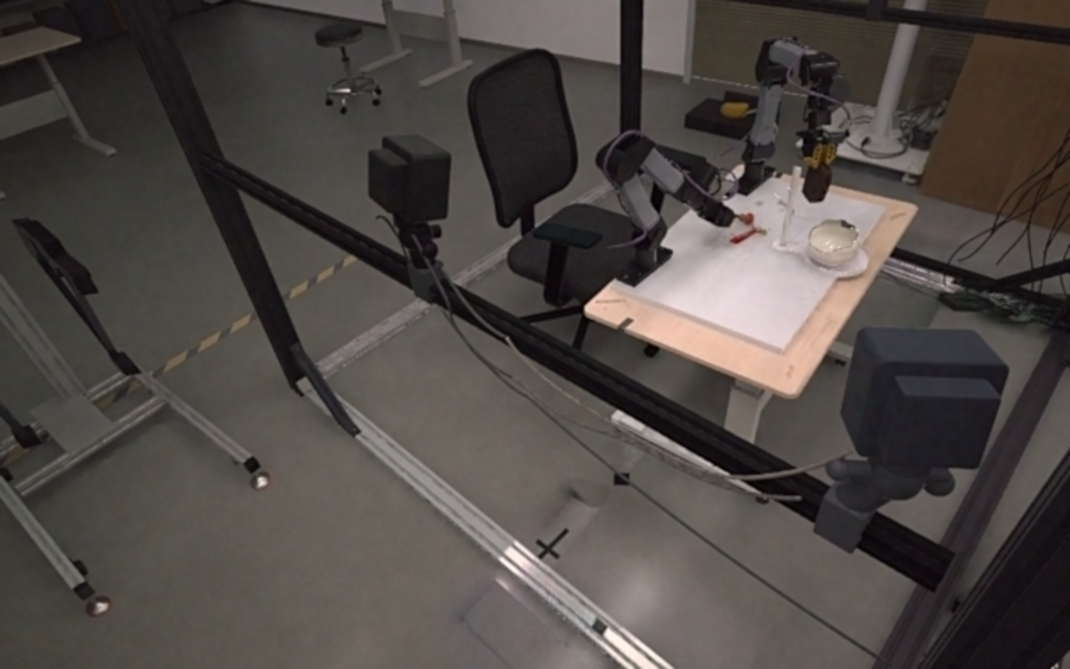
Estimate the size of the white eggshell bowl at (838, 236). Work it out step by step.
Actual size ≈ 13.6 cm
Edge pixels: (810, 254), (857, 230)
Size in the image = √((857 − 810)² + (254 − 230)²) = 53 px
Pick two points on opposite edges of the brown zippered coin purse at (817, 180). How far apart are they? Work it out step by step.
Actual size ≈ 11.2 cm
Edge pixels: (810, 203), (824, 161)
Size in the image = √((824 − 810)² + (203 − 161)²) = 44 px
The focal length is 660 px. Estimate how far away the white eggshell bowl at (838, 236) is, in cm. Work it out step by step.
Depth = focal length × actual size / size in the image = 660 × 13.6 / 53 = 169.4 cm
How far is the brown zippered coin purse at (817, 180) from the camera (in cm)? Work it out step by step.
Depth = focal length × actual size / size in the image = 660 × 11.2 / 44 = 168.0 cm
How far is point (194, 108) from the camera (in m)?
1.843
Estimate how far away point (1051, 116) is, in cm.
279.6
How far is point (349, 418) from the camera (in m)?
2.342
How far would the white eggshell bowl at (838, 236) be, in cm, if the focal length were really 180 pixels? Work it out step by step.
Depth = focal length × actual size / size in the image = 180 × 13.6 / 53 = 46.2 cm
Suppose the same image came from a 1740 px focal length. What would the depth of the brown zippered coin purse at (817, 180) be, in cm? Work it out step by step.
Depth = focal length × actual size / size in the image = 1740 × 11.2 / 44 = 442.9 cm
